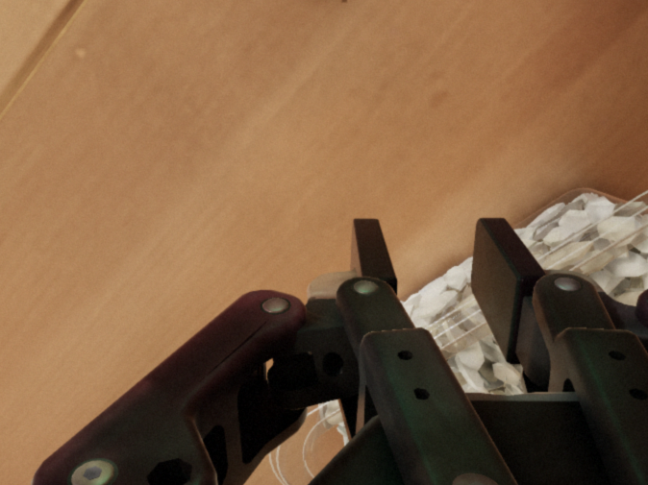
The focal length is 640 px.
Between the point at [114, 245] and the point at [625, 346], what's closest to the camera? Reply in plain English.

The point at [625, 346] is closest.

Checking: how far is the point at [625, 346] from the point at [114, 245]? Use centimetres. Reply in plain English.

approx 21.2 cm

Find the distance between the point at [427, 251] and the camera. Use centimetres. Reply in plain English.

Roughly 27.0 cm from the viewpoint.

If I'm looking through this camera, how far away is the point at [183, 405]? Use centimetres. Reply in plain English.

Depth: 9.4 cm.

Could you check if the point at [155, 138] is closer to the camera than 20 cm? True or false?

false

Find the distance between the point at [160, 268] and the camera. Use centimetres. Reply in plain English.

Roughly 27.0 cm from the viewpoint.

